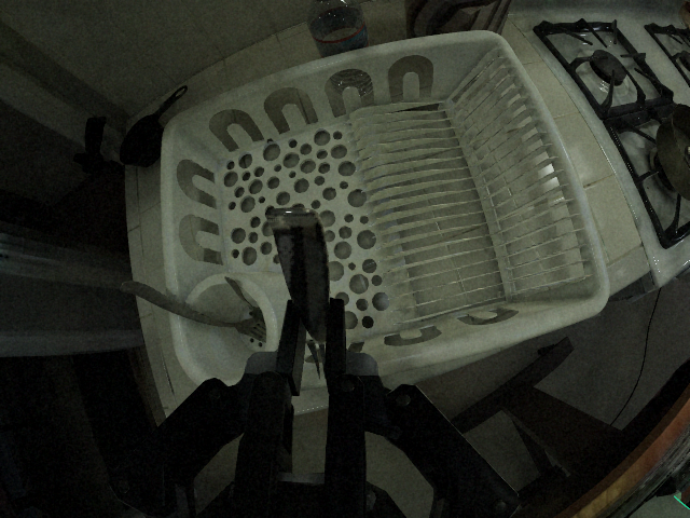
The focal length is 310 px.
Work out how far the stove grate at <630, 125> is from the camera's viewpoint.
It's 325 millimeters away.
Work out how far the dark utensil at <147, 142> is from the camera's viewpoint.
It's 485 millimeters away.
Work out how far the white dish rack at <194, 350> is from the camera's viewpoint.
It's 299 millimeters away.
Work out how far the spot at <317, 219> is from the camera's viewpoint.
It's 77 millimeters away.
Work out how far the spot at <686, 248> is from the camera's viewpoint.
It's 299 millimeters away.
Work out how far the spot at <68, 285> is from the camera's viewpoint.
It's 1075 millimeters away.
